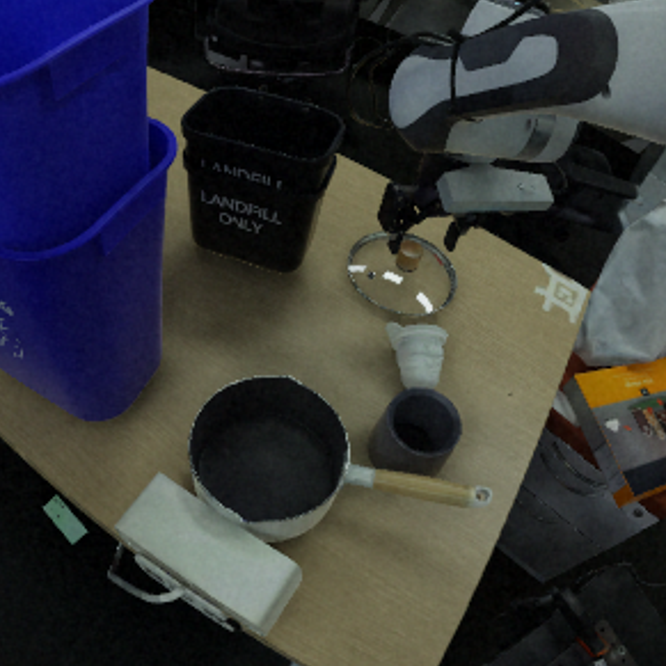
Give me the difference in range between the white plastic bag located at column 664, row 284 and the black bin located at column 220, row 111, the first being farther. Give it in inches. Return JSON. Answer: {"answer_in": 7.9}
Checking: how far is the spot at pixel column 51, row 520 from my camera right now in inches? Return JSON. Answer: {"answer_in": 47.9}
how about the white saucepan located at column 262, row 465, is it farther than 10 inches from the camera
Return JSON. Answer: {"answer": true}
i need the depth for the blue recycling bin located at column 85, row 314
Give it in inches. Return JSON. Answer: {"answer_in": 17.7}
